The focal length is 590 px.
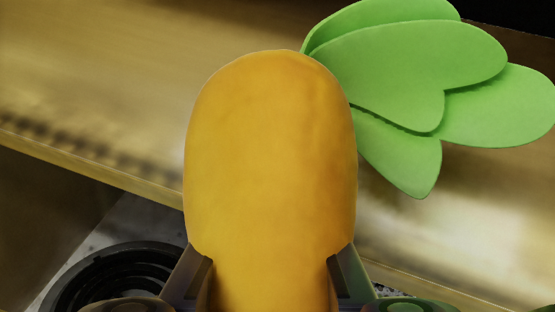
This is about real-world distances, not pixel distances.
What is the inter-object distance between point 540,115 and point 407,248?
5.2 cm

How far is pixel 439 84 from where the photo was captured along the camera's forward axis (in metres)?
0.143

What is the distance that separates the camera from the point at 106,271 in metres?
0.430

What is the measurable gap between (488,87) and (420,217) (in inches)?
1.91

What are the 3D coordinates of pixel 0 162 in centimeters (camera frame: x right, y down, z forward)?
(-16.9, 0.4, 36.2)

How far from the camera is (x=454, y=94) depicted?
14.5 centimetres

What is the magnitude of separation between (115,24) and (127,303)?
0.193 metres

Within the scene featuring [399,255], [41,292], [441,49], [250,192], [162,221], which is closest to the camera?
[250,192]

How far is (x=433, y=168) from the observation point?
0.479 feet

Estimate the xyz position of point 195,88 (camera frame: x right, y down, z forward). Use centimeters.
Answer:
(-3.0, -2.5, 21.7)

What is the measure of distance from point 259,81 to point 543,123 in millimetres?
67

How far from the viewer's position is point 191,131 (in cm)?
12.5

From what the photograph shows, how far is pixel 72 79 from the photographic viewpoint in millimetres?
221

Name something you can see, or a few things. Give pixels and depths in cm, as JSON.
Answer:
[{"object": "carrot toy", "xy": [352, 70], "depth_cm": 15.1}]

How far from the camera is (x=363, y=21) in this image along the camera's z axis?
0.473ft

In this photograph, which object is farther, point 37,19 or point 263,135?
point 37,19

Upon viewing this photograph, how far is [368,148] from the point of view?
6.11 inches

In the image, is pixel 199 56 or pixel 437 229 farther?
pixel 199 56
